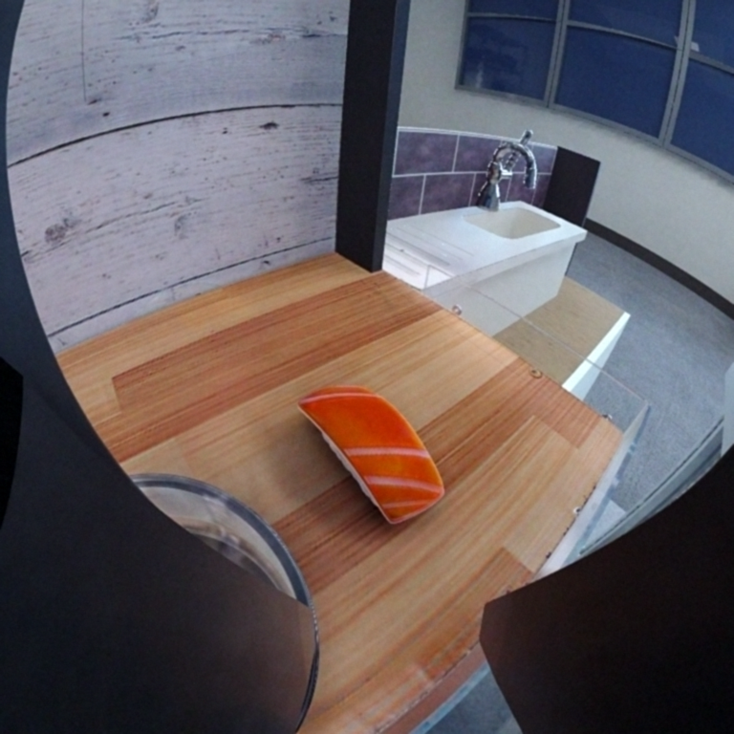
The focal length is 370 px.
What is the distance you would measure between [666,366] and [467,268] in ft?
4.783

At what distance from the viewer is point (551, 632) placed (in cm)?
4.0

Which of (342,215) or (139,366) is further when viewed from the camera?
(342,215)

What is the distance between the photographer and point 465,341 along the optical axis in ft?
0.716

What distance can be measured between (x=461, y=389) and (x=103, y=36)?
268 millimetres

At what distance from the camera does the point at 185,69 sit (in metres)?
0.141

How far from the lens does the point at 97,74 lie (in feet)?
0.365

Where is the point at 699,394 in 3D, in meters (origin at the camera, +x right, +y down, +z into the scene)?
(1.336, 0.110, 1.076)

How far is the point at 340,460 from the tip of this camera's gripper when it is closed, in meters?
0.083

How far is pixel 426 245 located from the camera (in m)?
0.327

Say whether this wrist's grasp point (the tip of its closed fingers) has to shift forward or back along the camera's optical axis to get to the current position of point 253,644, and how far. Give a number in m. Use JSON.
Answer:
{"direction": "back", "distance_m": 0.035}

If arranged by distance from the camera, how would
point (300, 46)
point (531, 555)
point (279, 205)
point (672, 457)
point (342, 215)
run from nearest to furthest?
point (531, 555), point (300, 46), point (279, 205), point (342, 215), point (672, 457)

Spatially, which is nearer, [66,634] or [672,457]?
[66,634]

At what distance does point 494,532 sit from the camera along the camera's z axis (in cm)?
12.8

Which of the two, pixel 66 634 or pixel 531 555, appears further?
pixel 531 555

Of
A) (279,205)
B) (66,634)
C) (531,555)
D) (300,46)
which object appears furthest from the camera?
(279,205)

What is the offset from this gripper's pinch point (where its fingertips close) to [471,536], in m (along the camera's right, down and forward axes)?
(0.032, 0.007, 0.059)

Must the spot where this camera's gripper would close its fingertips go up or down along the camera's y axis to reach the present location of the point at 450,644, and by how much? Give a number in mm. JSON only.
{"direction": "down", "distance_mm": 33}

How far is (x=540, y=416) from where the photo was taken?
0.578 ft

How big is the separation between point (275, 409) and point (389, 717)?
134 millimetres

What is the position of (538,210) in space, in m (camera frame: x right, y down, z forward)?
(0.260, -0.237, 0.491)

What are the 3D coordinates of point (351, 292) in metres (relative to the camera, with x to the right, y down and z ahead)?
(-0.011, -0.050, 0.249)

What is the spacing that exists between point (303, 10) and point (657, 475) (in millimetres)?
1193

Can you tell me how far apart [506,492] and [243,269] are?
0.717ft

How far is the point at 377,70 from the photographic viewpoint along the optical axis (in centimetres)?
18.2

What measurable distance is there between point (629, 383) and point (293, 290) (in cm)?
128.7

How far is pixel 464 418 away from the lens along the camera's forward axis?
6.78 inches
